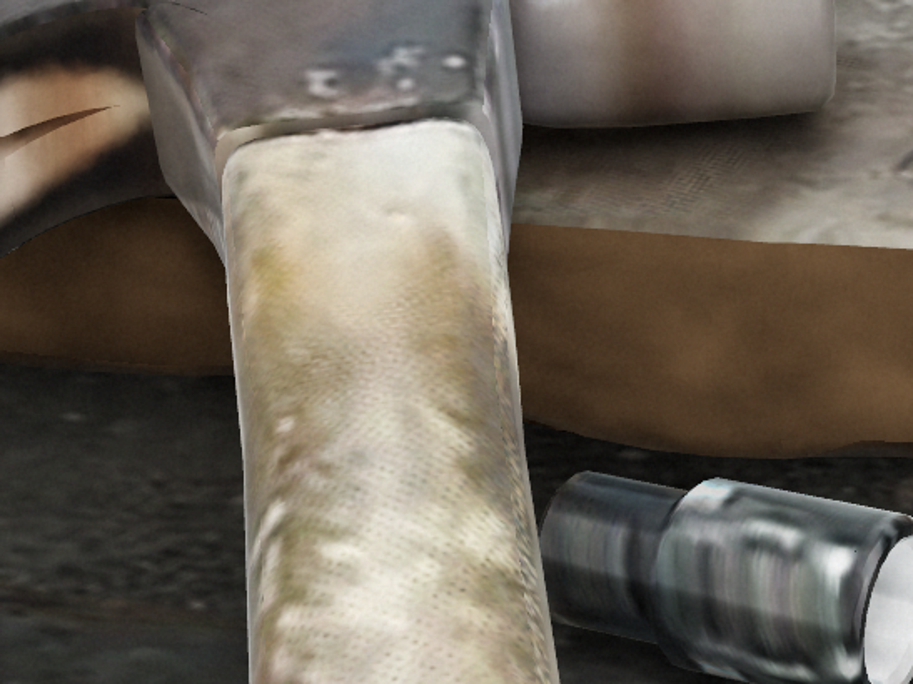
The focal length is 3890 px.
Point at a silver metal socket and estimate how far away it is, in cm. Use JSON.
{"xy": [650, 571], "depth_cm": 41.1}
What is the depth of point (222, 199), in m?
0.39
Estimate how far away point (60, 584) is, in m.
0.44
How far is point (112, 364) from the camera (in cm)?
45.2
